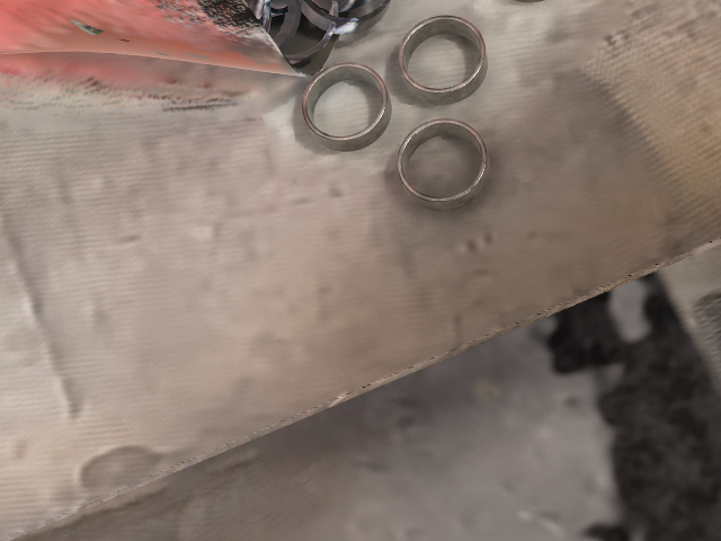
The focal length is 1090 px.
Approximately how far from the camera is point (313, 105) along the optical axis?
1.590 ft

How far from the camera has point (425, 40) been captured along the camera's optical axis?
1.594 feet

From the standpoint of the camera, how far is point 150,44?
448mm

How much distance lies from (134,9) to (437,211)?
5.77 inches

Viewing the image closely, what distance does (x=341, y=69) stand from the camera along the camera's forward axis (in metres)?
0.479

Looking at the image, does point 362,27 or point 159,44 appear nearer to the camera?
point 159,44

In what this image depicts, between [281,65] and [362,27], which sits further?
[362,27]

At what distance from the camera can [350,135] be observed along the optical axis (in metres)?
0.465

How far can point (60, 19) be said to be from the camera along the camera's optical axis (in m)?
0.443

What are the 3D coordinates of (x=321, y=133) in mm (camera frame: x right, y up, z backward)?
(-17, 59, -468)

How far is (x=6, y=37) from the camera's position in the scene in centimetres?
48.1

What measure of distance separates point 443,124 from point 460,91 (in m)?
0.017

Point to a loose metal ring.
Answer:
(335,144)

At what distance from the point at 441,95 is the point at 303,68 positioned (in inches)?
2.51

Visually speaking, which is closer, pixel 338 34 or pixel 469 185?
pixel 469 185

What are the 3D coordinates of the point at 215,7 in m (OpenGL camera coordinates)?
(-0.053, 0.096, -0.397)

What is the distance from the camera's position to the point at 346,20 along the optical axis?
473 mm

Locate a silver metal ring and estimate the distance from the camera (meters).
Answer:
(432, 132), 0.465 meters

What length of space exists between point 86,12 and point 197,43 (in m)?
0.045
